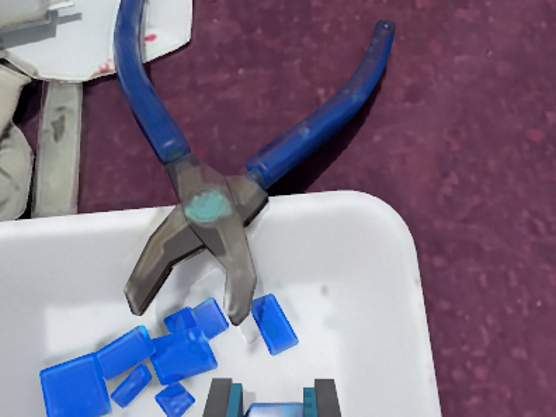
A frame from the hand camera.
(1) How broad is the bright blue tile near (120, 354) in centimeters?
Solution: I'd put it at 1.1 cm.
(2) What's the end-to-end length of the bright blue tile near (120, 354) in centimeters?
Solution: I'd say 2.1 cm.
